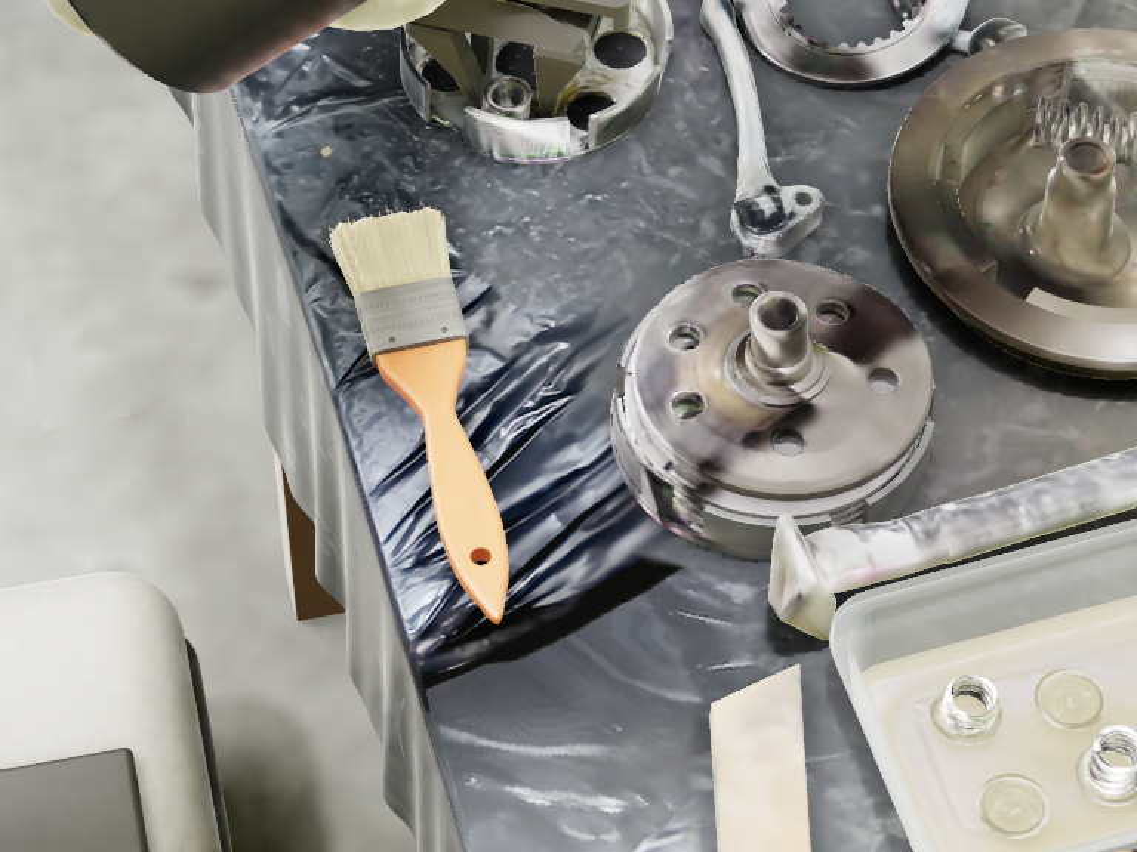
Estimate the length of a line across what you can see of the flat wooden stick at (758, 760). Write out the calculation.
Real size: about 3.2 cm
Edge pixels: (712, 763), (805, 757)
Size in pixels = sqrt((805 - 712)^2 + (763 - 757)^2) = 93 px
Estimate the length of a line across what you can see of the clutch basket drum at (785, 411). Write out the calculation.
Real size: about 11.9 cm
Edge pixels: (614, 391), (934, 429)
Size in pixels = sqrt((934 - 614)^2 + (429 - 391)^2) = 322 px
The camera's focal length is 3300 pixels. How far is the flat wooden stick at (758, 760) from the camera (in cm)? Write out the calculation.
Distance from the camera = focal length * real size / size in pixels = 3300 * 3.2 / 93 = 113.5 cm
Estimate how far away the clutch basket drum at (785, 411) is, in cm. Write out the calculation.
Distance from the camera = focal length * real size / size in pixels = 3300 * 11.9 / 322 = 122.0 cm
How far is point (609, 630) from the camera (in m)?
1.17
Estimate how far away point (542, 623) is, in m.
1.17
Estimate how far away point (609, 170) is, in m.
1.30
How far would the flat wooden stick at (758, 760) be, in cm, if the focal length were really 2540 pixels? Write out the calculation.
Distance from the camera = focal length * real size / size in pixels = 2540 * 3.2 / 93 = 87.4 cm
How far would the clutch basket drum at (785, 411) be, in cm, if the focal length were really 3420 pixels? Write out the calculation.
Distance from the camera = focal length * real size / size in pixels = 3420 * 11.9 / 322 = 126.4 cm
